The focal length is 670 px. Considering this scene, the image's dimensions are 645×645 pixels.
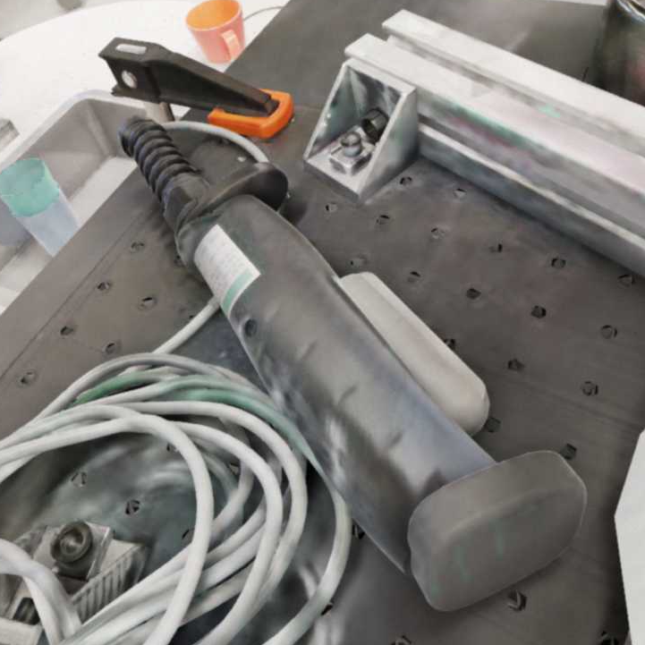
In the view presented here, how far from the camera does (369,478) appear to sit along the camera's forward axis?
0.604ft

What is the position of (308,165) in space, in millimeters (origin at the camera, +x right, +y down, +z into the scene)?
(-7, -74, 315)

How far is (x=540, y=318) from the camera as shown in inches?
9.76

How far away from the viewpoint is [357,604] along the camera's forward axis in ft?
0.660

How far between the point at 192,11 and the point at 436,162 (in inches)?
18.52

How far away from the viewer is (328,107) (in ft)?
0.997

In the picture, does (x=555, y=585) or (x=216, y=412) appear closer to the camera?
(x=555, y=585)

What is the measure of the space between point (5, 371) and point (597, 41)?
300 millimetres

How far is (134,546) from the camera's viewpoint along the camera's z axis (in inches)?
8.49

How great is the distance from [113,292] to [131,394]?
0.080 meters

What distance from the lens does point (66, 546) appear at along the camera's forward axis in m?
0.214

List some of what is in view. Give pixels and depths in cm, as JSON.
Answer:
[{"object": "coiled cable", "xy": [166, 600], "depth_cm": 16.8}, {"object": "mug", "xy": [228, 41], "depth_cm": 63.7}, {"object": "teal cup", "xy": [31, 174], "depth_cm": 61.3}]

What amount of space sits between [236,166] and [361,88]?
7.3 cm

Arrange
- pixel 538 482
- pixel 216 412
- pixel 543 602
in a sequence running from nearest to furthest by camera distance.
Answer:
pixel 538 482 → pixel 543 602 → pixel 216 412

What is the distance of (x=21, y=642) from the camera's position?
0.172 m

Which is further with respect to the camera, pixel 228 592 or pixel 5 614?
pixel 5 614

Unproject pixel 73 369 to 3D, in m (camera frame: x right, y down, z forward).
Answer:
(-0.100, 0.019, 0.273)

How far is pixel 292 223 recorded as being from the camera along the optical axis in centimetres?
30.0
